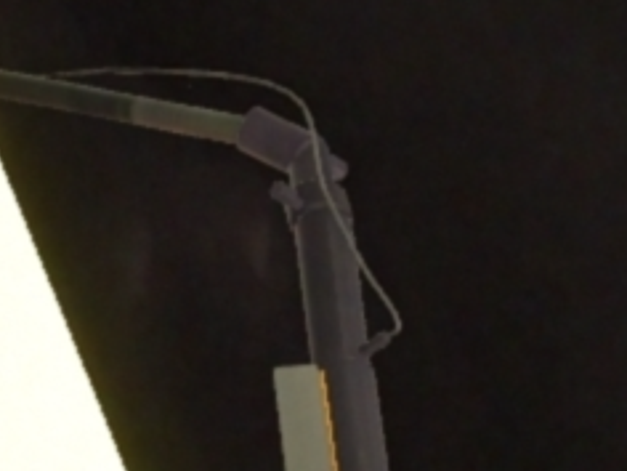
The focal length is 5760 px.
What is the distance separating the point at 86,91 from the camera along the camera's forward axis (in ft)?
15.105

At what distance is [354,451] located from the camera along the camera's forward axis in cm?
420.4

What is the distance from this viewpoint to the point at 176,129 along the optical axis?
451.4cm

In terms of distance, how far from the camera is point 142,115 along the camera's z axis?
454.4 centimetres

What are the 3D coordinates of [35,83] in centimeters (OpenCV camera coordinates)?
(-22.4, -12.2, 465.2)

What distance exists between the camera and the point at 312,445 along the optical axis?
422.2 centimetres

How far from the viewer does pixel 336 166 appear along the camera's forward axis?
4422 mm

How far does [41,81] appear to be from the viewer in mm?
4652

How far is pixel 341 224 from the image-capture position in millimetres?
4308

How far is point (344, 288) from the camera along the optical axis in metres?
4.301
